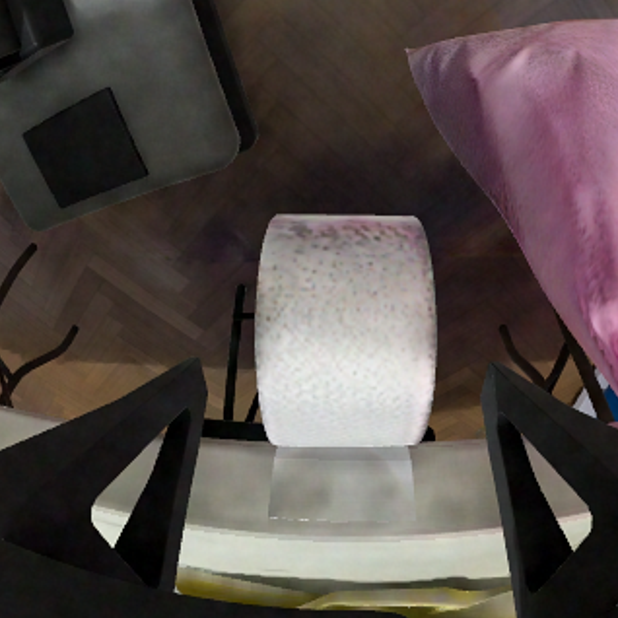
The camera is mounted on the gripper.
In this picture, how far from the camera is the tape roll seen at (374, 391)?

About 0.115 m.

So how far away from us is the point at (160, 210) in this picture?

About 0.877 m.

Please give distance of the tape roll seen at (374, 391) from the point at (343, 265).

About 0.036 m.

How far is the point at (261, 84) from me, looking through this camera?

About 0.679 m.

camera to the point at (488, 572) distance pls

About 0.166 m.

